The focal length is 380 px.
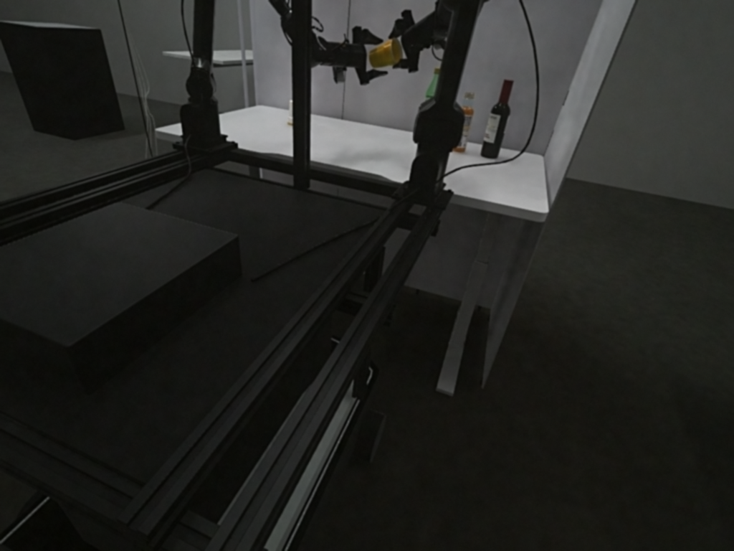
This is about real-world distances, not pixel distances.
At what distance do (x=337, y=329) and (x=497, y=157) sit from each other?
906mm

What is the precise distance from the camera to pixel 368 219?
0.809 metres

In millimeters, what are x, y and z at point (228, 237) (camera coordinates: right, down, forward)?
(-201, -56, 552)

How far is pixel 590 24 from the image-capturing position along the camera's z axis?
1.180m

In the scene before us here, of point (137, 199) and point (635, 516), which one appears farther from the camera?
point (635, 516)

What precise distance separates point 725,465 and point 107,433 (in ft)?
5.674

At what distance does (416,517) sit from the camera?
1.022 metres

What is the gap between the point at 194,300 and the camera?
504 millimetres

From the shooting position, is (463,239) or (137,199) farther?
(463,239)

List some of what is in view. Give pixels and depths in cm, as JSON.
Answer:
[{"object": "yellow cup", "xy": [385, 54], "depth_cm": 106.9}, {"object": "dark wine bottle", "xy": [499, 126], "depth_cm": 122.8}]

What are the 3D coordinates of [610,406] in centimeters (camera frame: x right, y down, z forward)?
(89.7, 48.2, 140.5)

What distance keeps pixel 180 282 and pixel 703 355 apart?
7.057 feet

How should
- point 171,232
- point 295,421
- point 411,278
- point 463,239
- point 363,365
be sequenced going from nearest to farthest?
point 295,421
point 171,232
point 363,365
point 463,239
point 411,278

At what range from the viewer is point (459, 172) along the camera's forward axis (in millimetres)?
1125

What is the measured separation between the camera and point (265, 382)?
0.397 metres

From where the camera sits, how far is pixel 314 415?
1.212 ft

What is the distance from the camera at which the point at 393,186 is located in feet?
3.035

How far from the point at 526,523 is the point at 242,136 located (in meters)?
1.412
